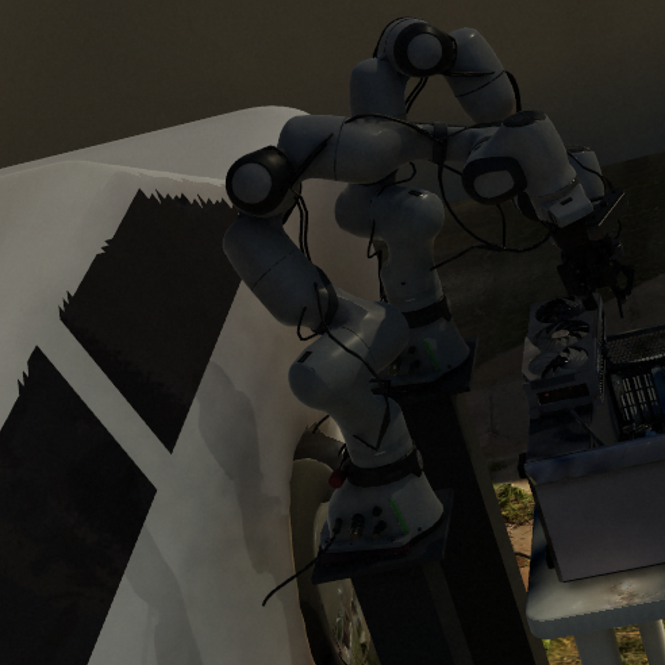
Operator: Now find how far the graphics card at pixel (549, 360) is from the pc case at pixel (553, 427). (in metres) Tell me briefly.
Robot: 0.14 m or so.
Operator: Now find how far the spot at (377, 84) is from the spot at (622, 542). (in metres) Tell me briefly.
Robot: 1.05 m or so.
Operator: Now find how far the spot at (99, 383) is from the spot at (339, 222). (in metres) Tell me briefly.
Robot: 0.67 m or so.
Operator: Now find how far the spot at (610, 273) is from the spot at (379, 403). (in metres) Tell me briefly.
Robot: 0.46 m or so.
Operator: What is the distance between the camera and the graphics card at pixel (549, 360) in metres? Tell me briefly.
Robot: Approximately 3.74 m.
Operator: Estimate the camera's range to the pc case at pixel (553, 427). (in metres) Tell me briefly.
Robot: It's roughly 3.66 m from the lens.
